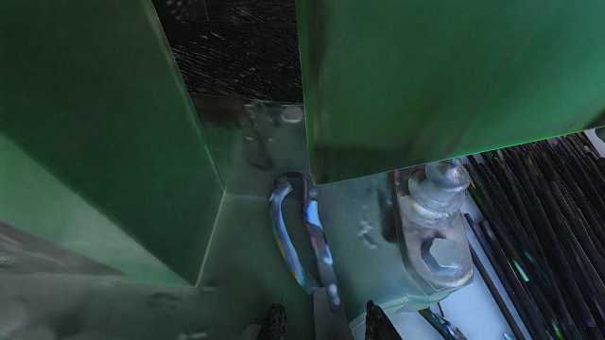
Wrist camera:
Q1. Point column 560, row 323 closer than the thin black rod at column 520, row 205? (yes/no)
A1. yes

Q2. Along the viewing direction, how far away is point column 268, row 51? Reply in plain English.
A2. That's 23.0 centimetres.

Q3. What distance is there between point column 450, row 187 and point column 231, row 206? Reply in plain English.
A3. It's about 10.5 centimetres.

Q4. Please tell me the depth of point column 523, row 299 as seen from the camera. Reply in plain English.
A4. Point column 523, row 299 sits about 13.8 centimetres away.

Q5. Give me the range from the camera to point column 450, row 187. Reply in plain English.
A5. Its depth is about 11.6 centimetres.

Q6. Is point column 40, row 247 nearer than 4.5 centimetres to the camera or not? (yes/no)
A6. no

